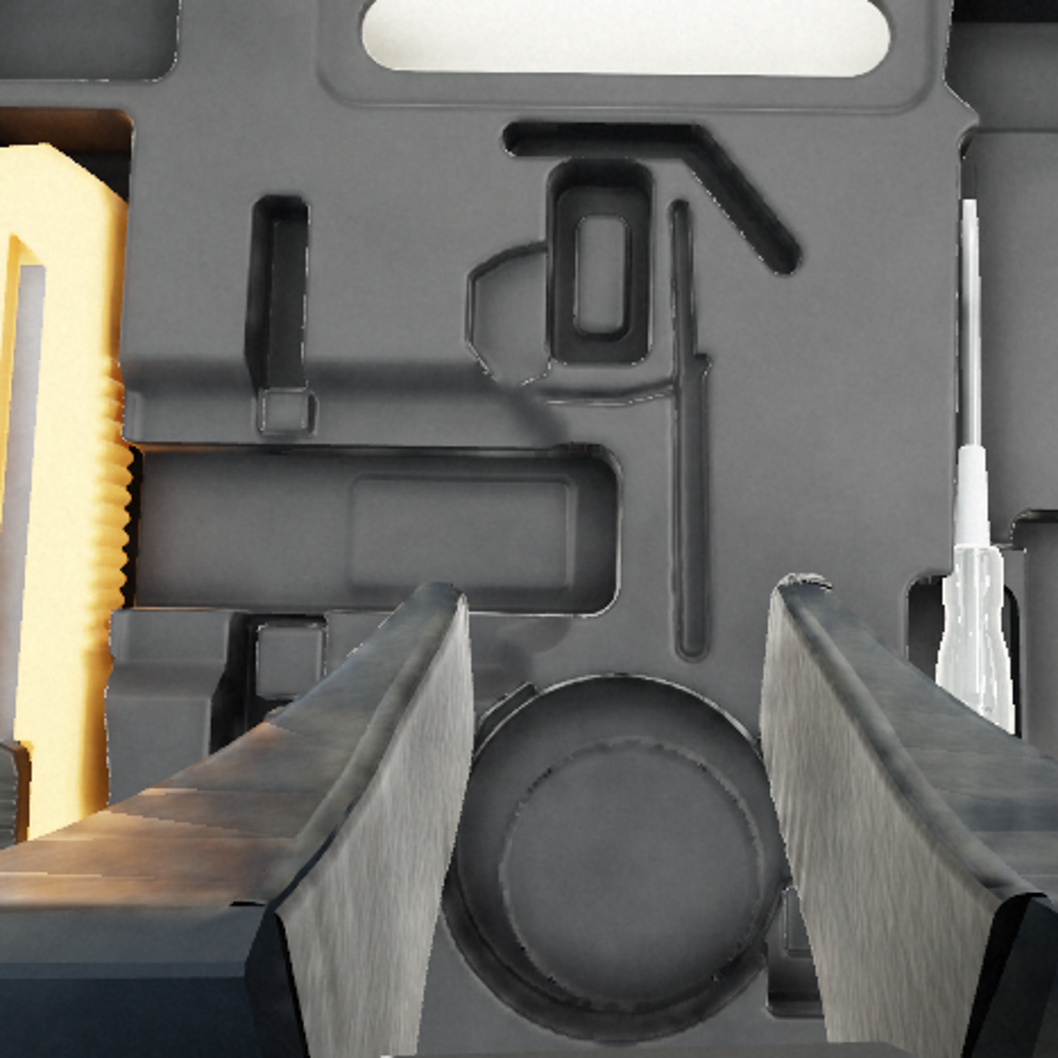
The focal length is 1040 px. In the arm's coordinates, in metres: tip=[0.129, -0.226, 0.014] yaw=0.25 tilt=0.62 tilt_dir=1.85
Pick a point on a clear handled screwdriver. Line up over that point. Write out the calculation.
Clear handled screwdriver: at (979, 642)
Going straight down, the gripper lands at: (623, 661)
Error right in the image ≈ 0.059 m
Error up in the image ≈ 0.004 m
Image right, in the arm's axes = (cos(yaw), sin(yaw)) = (cos(0.25), sin(0.25)) = (0.969, 0.247)
Image up, in the arm's axes = (-sin(yaw), cos(yaw)) = (-0.247, 0.969)
Move = error right * image right + error up * image up = 0.059 * (0.969, 0.247) + 0.004 * (-0.247, 0.969) = (0.056, 0.018) m
Goal = tip + move = (0.129, -0.226) + (0.056, 0.018) = (0.185, -0.208) m
Distance to move = sqrt(0.056^2 + 0.018^2) = 0.059 m
Lined up to begin with (within 0.02 m)? 0.059 >= 0.02, so no
